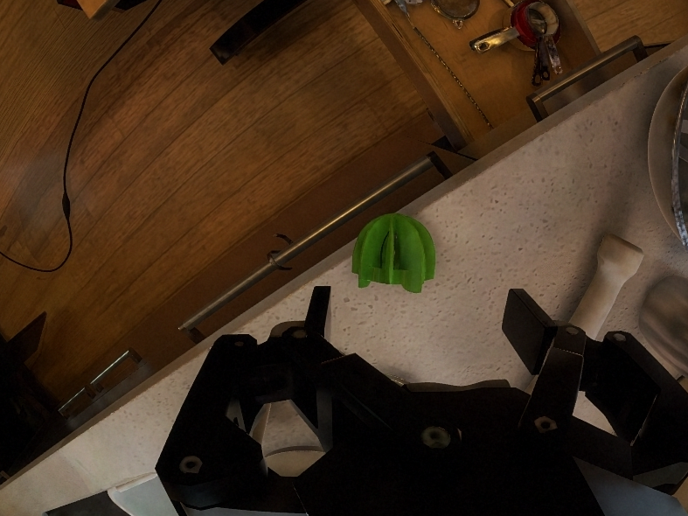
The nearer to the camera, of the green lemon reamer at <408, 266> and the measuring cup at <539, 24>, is the green lemon reamer.
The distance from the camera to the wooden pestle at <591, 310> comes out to 0.272m.
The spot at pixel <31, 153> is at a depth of 1.136m.
